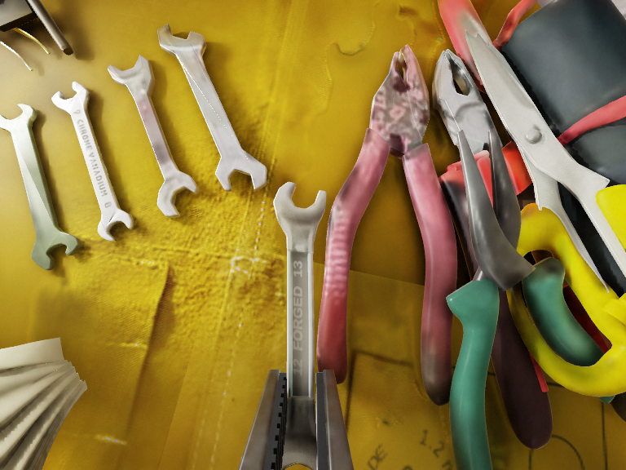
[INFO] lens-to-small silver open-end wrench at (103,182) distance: 168 mm
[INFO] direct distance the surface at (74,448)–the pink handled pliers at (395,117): 261 mm
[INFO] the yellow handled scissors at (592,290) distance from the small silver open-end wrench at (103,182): 273 mm
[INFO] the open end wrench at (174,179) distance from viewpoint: 169 mm
